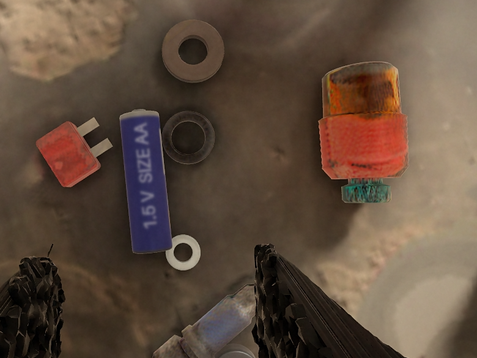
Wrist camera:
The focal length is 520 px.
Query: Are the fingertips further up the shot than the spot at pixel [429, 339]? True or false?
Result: True.
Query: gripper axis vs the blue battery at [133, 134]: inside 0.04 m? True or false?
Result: true
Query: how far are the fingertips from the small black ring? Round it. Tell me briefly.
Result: My estimate: 0.10 m.
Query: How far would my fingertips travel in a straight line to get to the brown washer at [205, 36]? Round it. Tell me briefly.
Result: 0.12 m in a straight line.
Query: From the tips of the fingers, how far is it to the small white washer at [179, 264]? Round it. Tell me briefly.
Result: 0.10 m.
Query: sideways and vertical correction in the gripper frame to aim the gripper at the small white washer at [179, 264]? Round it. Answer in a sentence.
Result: The in-plane displacement from the gripper axis to the small white washer at [179, 264] amounts to 0.01 m to the right and 0.06 m down.
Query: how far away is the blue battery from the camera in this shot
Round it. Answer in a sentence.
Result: I'd estimate 0.19 m.
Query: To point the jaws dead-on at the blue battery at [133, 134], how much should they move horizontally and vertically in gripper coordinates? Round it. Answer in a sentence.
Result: Shift 0.01 m to the left and 0.02 m down.
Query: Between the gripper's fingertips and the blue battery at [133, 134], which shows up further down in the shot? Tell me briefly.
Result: The gripper's fingertips are further down in the shot.
